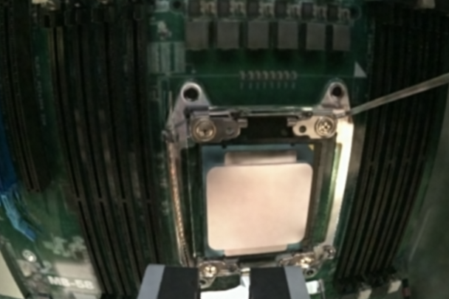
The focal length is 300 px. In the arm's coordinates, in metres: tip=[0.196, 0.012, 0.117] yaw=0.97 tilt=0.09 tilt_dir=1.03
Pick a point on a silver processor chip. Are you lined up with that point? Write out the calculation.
Silver processor chip: pixel (256, 184)
Spot straight below the gripper: (217, 214)
Gap right in the image ≈ 0.015 m
Gap up in the image ≈ 0.012 m
Image right, in the arm's axes = (cos(yaw), sin(yaw)) = (cos(0.97), sin(0.97)) = (0.565, 0.825)
Image up, in the arm's axes = (-sin(yaw), cos(yaw)) = (-0.825, 0.565)
Move = gap right × image right + gap up × image up = 0.015 × (0.565, 0.825) + 0.012 × (-0.825, 0.565) = (-0.001, 0.019) m
New position = tip + move = (0.196, 0.012) + (-0.001, 0.019) = (0.195, 0.031) m
Length of the move = √((-0.001)² + 0.019²) = 0.019 m
Lined up (within 0.02 m)? 0.019 < 0.02, so yes
